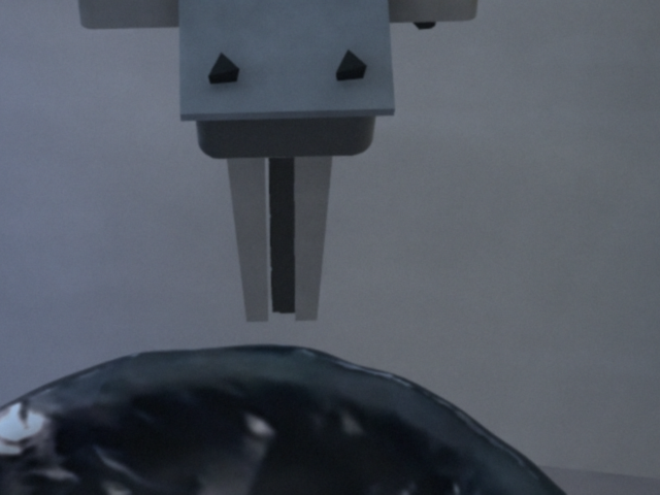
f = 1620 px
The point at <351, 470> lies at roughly fifty-two centimetres from the camera.
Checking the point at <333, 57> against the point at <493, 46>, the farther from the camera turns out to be the point at <493, 46>.
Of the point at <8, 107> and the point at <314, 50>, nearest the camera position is the point at <314, 50>.
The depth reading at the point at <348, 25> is twenty-one centimetres.
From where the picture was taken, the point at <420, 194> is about sixty-four centimetres away.
